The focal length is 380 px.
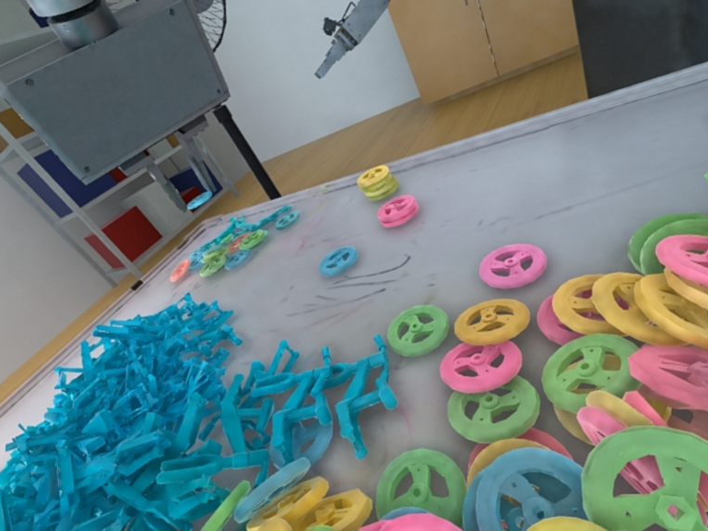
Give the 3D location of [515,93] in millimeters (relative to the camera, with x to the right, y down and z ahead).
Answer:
(771, -826, 1852)

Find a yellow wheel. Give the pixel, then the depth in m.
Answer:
[607,286], 0.131 m

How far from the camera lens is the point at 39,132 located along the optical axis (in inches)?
10.39

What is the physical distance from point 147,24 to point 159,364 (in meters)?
0.249

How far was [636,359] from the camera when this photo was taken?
0.356ft

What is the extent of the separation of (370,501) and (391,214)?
196 mm

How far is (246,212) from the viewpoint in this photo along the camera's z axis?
0.507 meters

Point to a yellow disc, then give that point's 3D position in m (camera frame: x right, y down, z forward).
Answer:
(509,328), at (0.059, 0.024, 0.148)

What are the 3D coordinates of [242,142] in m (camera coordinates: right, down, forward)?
(-0.441, -0.484, 1.475)

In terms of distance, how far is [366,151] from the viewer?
89.22 inches

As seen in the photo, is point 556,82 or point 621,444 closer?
point 621,444

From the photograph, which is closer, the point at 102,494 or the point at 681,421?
the point at 681,421

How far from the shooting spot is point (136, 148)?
31.8 cm

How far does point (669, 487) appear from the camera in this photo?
0.077 metres

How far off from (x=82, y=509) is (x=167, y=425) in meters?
0.051

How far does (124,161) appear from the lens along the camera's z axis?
31.9cm

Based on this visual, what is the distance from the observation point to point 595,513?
0.080m

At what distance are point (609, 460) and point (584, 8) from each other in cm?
58.5

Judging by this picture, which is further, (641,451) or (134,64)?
(134,64)
